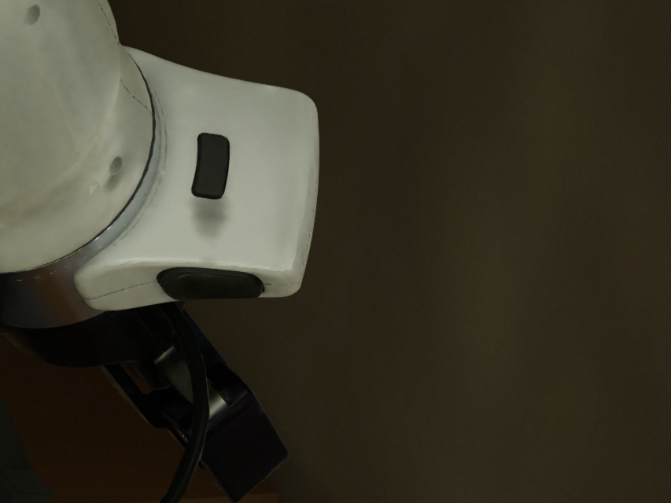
Q: Which is farther from the spot the photo was taken from, the spot at pixel 412,288 or the spot at pixel 609,430?
A: the spot at pixel 412,288
Q: How much farther off is the spot at pixel 217,71 than the spot at pixel 570,474?
A: 3.4ft
Q: Report the depth value at the spot at pixel 147,116.
A: 2.1ft
Q: Could you estimate how far the spot at pixel 234,58 is from the camera?
A: 8.8ft
Q: What's the camera depth reading for the spot at pixel 443,153?
A: 6.5ft
